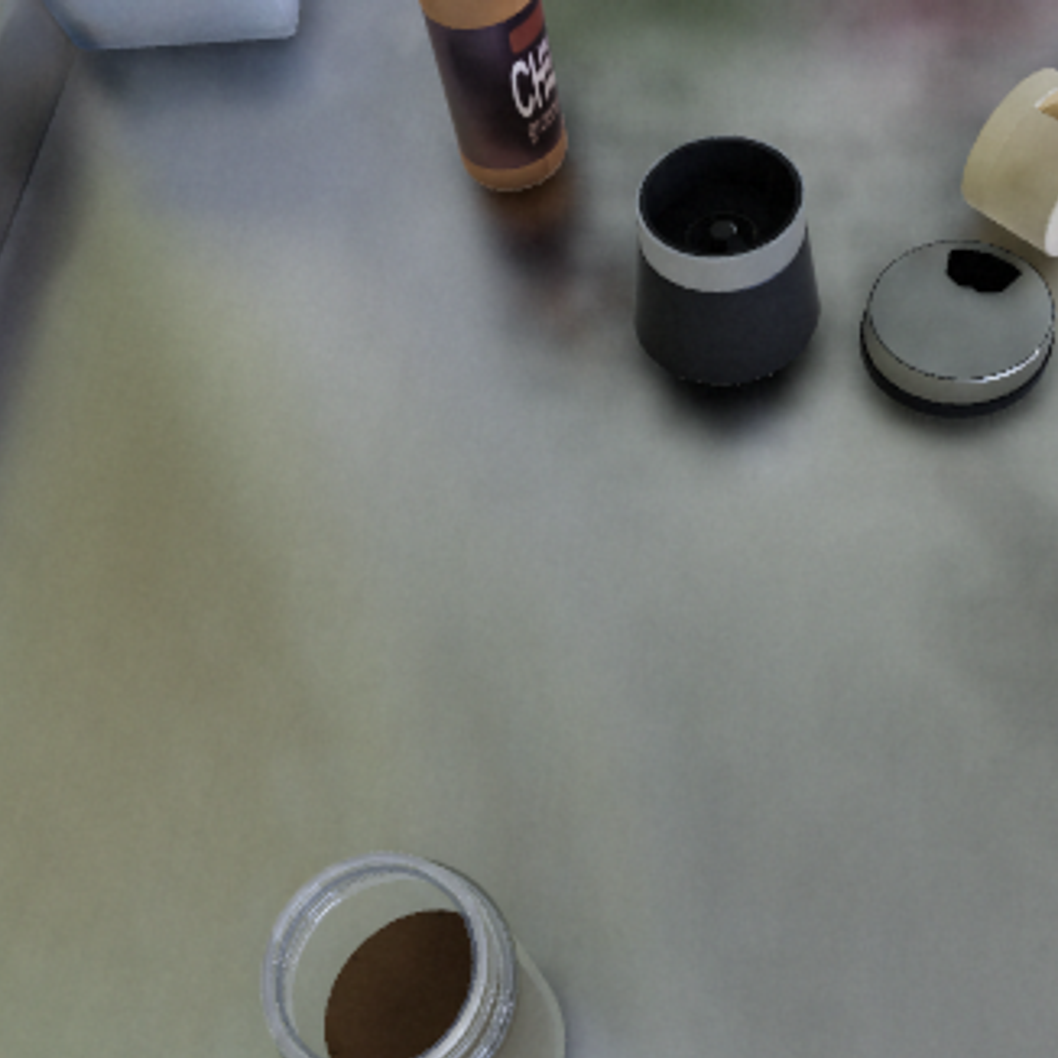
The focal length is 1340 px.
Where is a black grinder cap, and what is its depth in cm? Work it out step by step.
Location: (705, 241)
Opposite edges: (726, 136), (726, 386)
Span in the image = 386 - 136 = 250 px
Physical span ≈ 7.5 cm
Depth = focal length * physical span / span in the image = 1340 * 7.5 / 250 = 40.2 cm
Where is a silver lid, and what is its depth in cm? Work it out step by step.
Location: (997, 329)
Opposite edges: (860, 329), (1053, 329)
Span in the image = 1053 - 860 = 193 px
Physical span ≈ 5.7 cm
Depth = focal length * physical span / span in the image = 1340 * 5.7 / 193 = 39.6 cm
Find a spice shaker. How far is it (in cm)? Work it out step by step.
Location: (530, 128)
Opposite edges: (448, 101), (554, 73)
Span in the image = sqrt((554 - 448)^2 + (101 - 73)^2) = 110 px
Physical span ≈ 3.7 cm
Depth = focal length * physical span / span in the image = 1340 * 3.7 / 110 = 45.1 cm
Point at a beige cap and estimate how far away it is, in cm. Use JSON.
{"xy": [1046, 157], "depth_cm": 40.0}
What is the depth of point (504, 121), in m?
0.451
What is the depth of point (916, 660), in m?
0.373
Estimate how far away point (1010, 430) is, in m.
0.405
